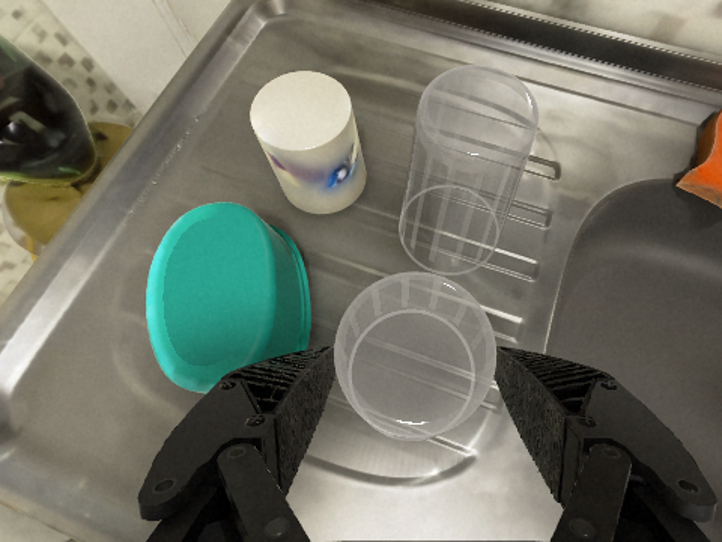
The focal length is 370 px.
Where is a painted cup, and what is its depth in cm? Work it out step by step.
Position in the image: (282, 110)
Edge pixels: (270, 162), (354, 121)
Apparent size = √((354 - 270)² + (162 - 121)²) = 93 px
Physical size ≈ 7.0 cm
Distance = focal length · physical size / apparent size = 370 · 7.0 / 93 = 27.8 cm
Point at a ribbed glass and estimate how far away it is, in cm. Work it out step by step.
Position in the image: (417, 357)
Edge pixels: (357, 296), (473, 412)
Apparent size = √((473 - 357)² + (412 - 296)²) = 164 px
Physical size ≈ 6.1 cm
Distance = focal length · physical size / apparent size = 370 · 6.1 / 164 = 13.8 cm
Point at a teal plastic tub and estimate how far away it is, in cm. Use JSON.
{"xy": [230, 295], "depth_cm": 23.6}
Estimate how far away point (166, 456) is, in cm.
8.2
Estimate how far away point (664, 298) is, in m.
0.41
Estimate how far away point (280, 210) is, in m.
0.33
